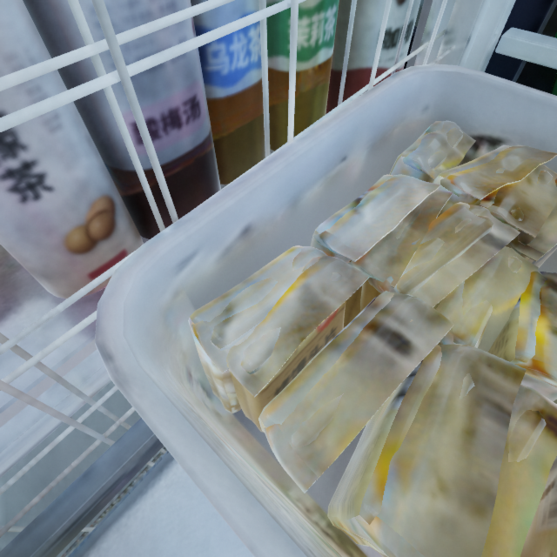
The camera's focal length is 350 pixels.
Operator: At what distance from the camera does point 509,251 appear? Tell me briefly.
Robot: Roughly 134 mm from the viewpoint.
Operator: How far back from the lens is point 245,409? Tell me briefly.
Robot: Roughly 143 mm.
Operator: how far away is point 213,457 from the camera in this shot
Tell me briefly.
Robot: Close to 77 mm.
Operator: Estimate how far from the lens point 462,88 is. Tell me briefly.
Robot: About 178 mm.
